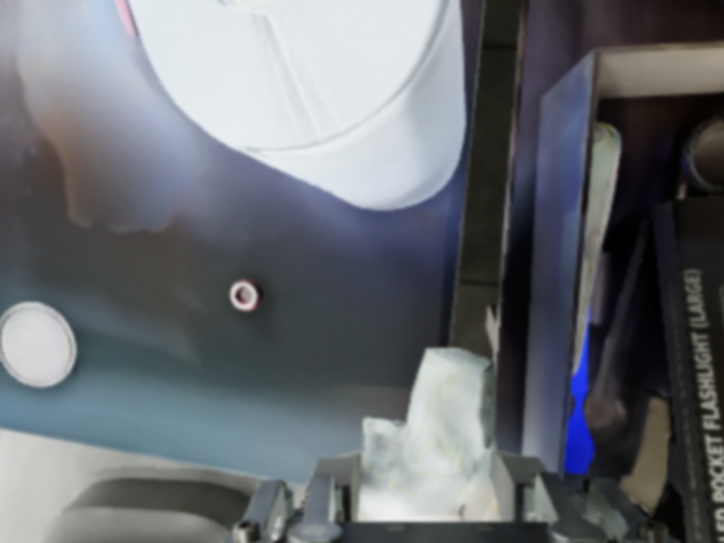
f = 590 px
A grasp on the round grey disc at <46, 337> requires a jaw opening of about 4.4 centimeters.
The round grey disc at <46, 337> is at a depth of 30.4 centimeters.
